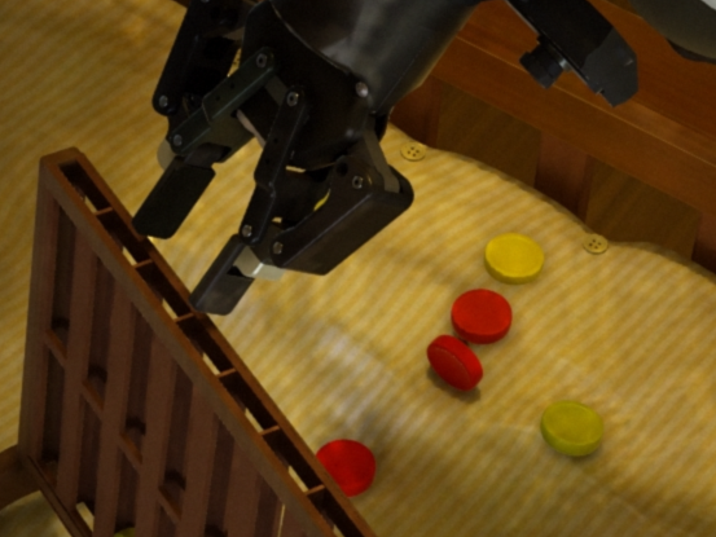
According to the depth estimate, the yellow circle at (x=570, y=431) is 4.8 ft from the camera.
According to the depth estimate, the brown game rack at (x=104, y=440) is 4.3 ft from the camera.
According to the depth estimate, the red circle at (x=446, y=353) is 4.8 ft from the camera.
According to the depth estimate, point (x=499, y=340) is 5.0 ft from the camera.
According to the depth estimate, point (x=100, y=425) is 4.4 ft from the camera.
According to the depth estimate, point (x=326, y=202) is 3.7 ft from the camera.
